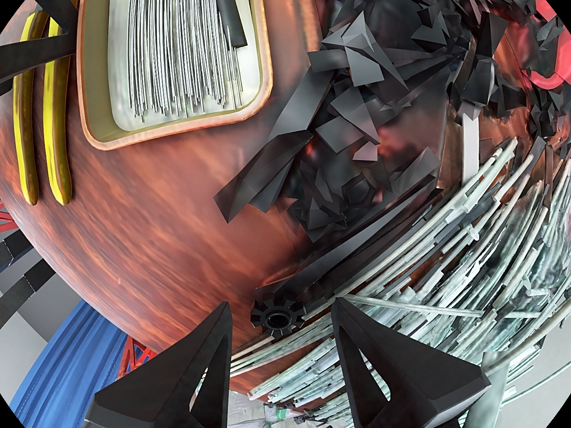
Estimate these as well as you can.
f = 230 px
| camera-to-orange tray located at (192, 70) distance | 70 millimeters |
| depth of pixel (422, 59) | 69 millimeters |
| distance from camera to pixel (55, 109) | 64 millimeters |
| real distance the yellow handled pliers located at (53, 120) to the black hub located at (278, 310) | 144 millimeters |
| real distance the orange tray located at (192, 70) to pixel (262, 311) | 104 millimeters |
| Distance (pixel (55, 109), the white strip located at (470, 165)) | 199 millimeters |
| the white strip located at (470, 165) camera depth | 82 millimeters |
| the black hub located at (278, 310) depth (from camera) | 98 millimeters |
